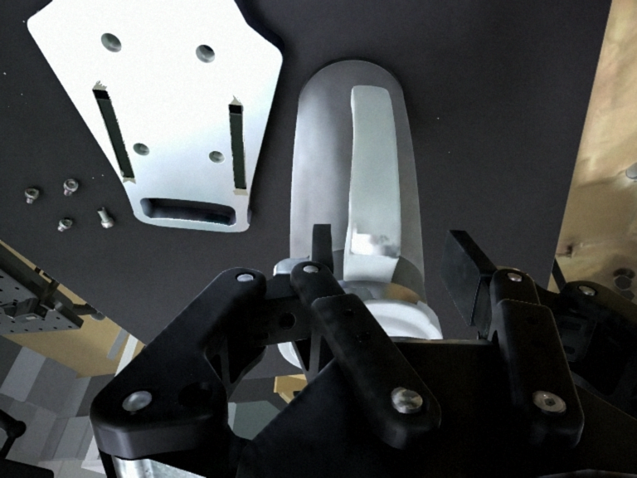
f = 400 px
How far back from the lens is pixel column 207, row 469?
1. 0.14 m
2. 0.07 m
2
Say the depth of pixel column 72, row 81.
1. 0.16 m
2. 0.33 m
2
which is deeper the metal mounting plate at column 136, row 102 or pixel column 508, row 390
1. pixel column 508, row 390
2. the metal mounting plate at column 136, row 102
2
